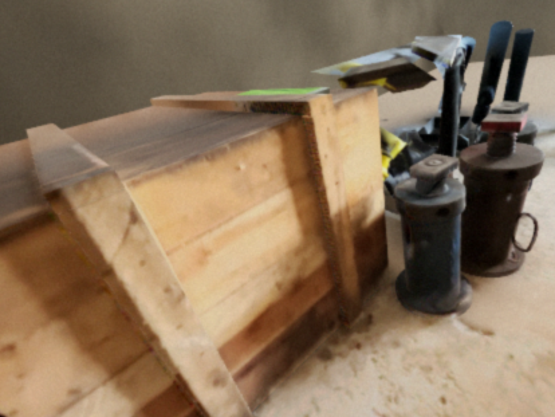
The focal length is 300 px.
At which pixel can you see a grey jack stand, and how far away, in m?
[422,215], 0.433 m

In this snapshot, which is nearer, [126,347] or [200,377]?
[126,347]

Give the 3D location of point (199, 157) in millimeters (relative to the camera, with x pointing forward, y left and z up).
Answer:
(309, 71, 50)

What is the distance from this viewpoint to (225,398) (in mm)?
386

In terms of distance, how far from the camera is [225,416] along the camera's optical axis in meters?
0.394

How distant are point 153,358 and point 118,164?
0.685 feet

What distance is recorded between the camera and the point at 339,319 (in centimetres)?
53.0

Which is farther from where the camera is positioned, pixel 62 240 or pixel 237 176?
pixel 237 176

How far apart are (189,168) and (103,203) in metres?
0.079

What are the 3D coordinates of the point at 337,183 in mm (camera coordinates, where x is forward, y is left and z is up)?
(405, -88, 35)

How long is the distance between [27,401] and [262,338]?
0.237 metres

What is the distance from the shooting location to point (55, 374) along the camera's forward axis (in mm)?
287

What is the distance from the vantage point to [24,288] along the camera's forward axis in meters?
0.260

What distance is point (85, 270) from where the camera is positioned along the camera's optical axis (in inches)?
11.00

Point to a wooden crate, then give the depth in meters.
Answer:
[176, 251], 0.320 meters

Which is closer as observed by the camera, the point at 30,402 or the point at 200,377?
the point at 30,402

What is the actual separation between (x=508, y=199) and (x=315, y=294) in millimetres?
369

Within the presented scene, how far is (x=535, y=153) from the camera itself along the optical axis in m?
0.438

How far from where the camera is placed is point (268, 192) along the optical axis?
36.7 centimetres
